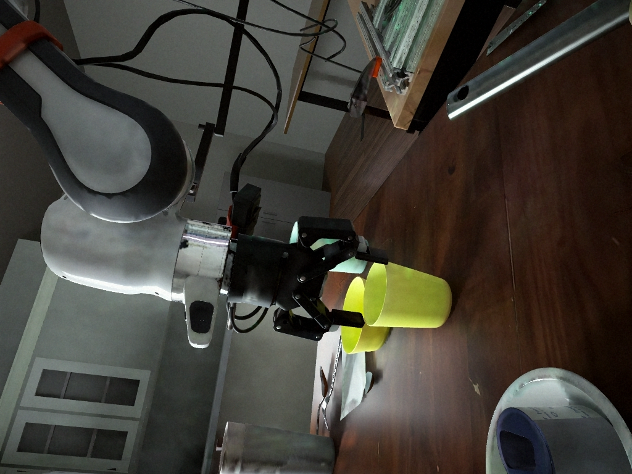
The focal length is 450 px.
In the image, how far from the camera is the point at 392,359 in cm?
64.8

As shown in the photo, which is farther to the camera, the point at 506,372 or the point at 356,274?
the point at 356,274

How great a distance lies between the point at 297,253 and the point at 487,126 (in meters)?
0.255

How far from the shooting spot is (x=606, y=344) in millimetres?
303

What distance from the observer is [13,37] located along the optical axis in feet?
1.124

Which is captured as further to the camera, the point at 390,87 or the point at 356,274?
the point at 356,274

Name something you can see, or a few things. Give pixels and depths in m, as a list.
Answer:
- silver fork [516, 25]: 0.475 m
- white napkin [350, 363]: 0.825 m
- grey container [233, 450]: 0.778 m
- yellow cup [388, 305]: 0.484 m
- metal pot [592, 17]: 0.254 m

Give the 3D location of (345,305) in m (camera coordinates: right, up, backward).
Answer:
(0.049, -0.115, -0.767)

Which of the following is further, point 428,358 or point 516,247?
point 428,358

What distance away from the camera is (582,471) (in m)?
0.257

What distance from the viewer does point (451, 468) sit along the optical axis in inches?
17.91

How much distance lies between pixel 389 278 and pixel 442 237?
0.391 feet

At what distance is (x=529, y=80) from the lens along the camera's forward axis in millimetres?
445

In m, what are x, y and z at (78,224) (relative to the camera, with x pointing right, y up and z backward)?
(-0.224, 0.011, -0.428)

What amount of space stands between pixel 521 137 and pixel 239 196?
302mm

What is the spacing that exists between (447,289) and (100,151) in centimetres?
37.5

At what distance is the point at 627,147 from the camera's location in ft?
1.036

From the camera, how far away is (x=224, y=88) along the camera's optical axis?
1243mm
